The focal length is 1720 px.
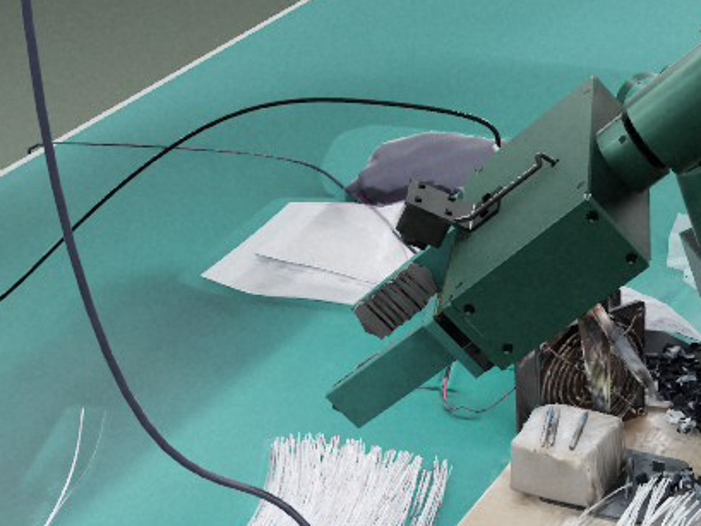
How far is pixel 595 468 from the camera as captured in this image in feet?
4.83

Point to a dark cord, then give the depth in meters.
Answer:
(47, 137), 1.088 meters

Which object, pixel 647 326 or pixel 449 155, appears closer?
pixel 647 326

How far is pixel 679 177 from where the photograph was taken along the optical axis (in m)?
1.48

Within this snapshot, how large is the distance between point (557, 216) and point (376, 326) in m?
0.19

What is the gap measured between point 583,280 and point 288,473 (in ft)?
2.73

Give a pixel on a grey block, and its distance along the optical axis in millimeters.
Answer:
(566, 484), 1479 millimeters

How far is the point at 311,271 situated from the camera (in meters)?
1.93

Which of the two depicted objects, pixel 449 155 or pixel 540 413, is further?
pixel 449 155

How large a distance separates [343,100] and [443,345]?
74.2 cm

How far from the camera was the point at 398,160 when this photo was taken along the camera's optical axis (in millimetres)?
2129

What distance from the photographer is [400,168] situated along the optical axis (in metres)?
2.11

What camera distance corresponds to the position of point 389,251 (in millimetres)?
1943

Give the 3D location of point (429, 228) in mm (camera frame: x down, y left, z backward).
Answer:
(-17, -38, -840)

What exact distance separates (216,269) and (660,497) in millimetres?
658

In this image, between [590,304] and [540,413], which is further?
[540,413]

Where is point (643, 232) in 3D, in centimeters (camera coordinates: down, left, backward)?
(-1.4, -13.3, -78.5)

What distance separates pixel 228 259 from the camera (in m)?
1.98

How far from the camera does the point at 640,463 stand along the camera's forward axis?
5.064ft
